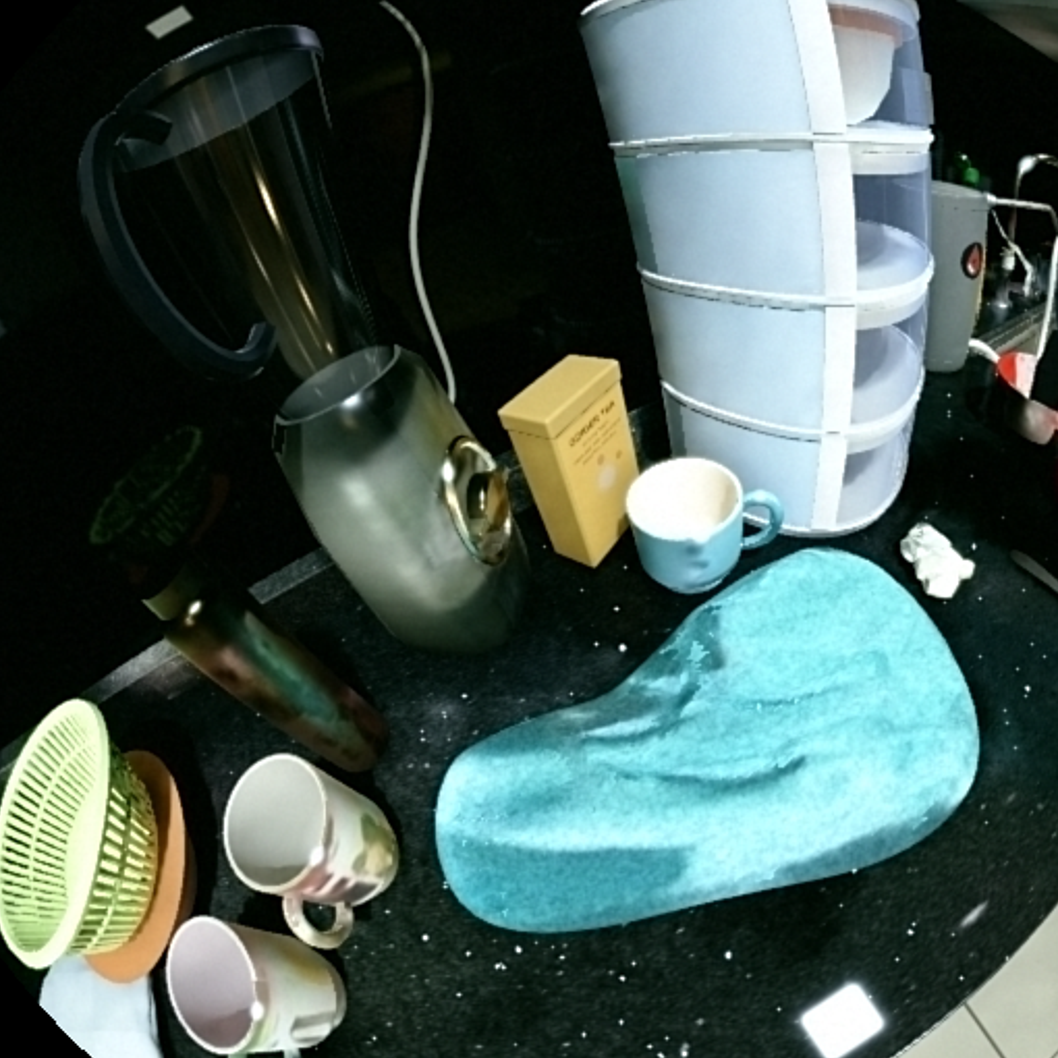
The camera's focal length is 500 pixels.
Q1. Measure the width of the blue mug at pixel [685, 550] from the image.
Options: 9.7 cm | 22.6 cm | 14.8 cm
A1. 9.7 cm

